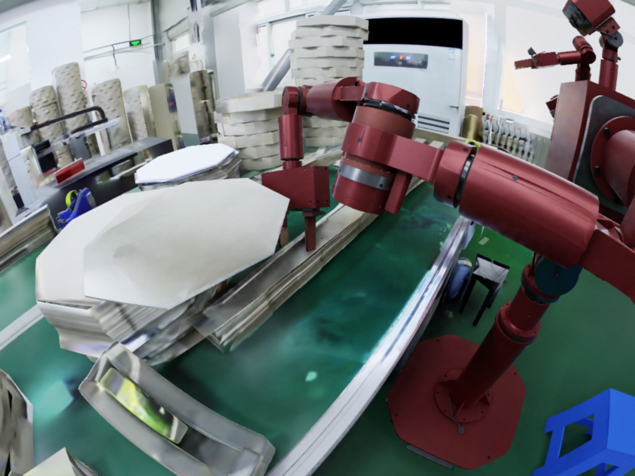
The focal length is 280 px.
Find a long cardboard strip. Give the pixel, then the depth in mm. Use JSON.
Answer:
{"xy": [228, 295], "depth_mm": 371}

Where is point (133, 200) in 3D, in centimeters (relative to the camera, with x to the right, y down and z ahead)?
(-39.8, -8.1, 50.8)

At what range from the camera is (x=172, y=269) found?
0.32m

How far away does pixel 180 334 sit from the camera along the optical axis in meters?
0.38

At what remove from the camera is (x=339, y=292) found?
1.688 feet

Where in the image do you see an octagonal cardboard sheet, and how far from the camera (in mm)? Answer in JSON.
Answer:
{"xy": [185, 224], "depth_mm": 403}

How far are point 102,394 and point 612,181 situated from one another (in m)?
0.66

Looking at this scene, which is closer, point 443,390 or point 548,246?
point 548,246

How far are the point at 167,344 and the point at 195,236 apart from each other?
17.9cm

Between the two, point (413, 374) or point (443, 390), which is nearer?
point (443, 390)

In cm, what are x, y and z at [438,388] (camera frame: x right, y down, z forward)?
(47.8, 59.3, 91.8)

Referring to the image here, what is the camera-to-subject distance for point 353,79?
13.29 inches

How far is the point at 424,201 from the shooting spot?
809mm

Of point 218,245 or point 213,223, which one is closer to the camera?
point 218,245

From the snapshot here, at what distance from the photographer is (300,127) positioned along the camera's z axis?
49.5 cm

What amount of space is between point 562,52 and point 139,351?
52.40 inches

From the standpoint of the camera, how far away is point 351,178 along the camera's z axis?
0.931ft

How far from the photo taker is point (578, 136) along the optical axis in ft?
0.89

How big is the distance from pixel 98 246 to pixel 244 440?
36.9cm
